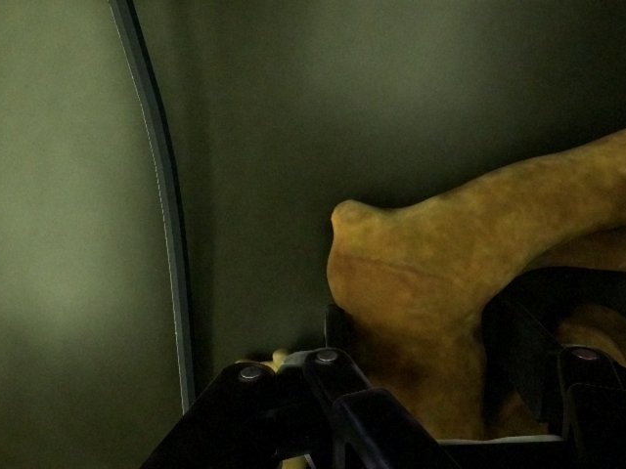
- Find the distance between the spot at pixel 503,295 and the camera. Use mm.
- 189 millimeters
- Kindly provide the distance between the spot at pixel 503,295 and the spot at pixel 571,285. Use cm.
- 2.6 centimeters
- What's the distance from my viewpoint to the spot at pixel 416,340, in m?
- 0.142 meters
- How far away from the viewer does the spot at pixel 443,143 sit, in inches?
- 6.9 inches
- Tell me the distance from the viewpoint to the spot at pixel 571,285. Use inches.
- 7.4 inches
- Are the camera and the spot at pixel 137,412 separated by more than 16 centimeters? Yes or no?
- Yes
